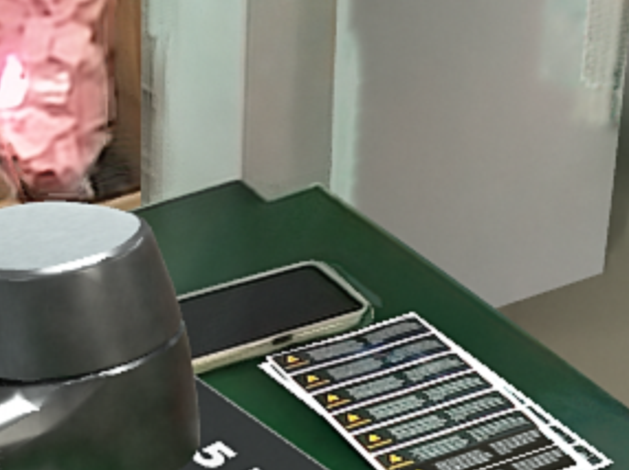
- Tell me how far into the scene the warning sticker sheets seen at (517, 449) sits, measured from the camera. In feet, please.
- 5.8 ft.
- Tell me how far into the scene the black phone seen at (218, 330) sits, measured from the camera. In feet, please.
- 6.2 ft.
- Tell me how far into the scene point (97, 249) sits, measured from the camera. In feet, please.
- 3.6 ft.
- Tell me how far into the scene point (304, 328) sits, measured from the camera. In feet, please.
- 6.2 ft.
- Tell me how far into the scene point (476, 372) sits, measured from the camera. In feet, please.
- 6.1 ft.
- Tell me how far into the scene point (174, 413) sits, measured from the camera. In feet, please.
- 3.7 ft.
